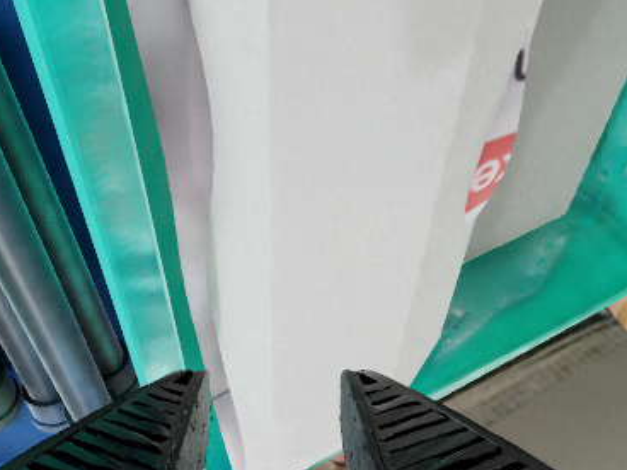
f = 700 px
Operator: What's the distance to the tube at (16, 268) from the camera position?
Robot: 29 centimeters
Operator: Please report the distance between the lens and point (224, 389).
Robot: 25 centimeters
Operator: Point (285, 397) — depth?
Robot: 24 centimeters
